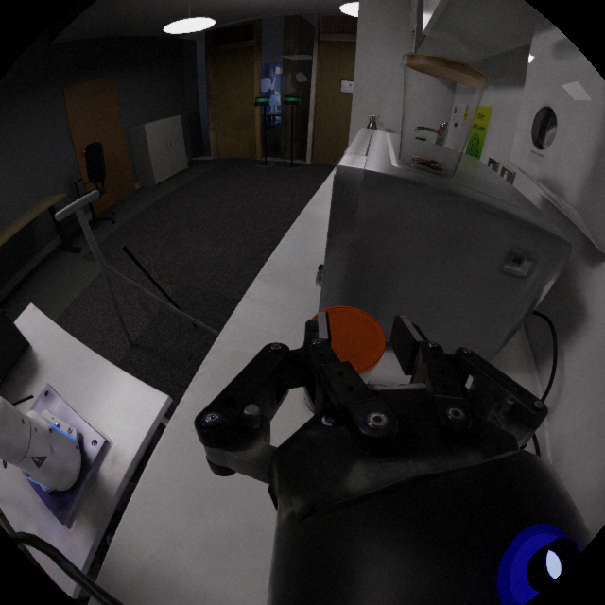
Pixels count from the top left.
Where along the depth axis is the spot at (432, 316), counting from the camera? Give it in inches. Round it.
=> 12
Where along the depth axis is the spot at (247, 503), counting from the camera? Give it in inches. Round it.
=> 9
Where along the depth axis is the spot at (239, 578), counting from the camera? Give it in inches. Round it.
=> 6
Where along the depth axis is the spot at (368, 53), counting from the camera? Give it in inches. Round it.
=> 36
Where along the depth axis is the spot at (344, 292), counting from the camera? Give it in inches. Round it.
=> 13
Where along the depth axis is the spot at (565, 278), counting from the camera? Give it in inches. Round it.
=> 11
